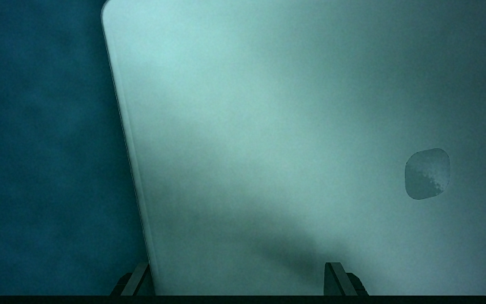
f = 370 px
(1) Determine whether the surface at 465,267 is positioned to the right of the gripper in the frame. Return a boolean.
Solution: true
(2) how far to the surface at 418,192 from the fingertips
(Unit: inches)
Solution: roughly 4.2 in
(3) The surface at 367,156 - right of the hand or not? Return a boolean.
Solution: true
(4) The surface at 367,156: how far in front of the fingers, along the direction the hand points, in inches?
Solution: Approx. 0.4 in.
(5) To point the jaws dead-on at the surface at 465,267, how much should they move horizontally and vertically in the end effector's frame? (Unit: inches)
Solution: The gripper should go 5.3 in right and 0.5 in down.
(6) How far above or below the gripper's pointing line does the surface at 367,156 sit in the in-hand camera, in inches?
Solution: Shift 2.3 in up to line up.
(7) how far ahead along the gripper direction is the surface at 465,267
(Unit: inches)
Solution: 1.1 in in the pointing direction.
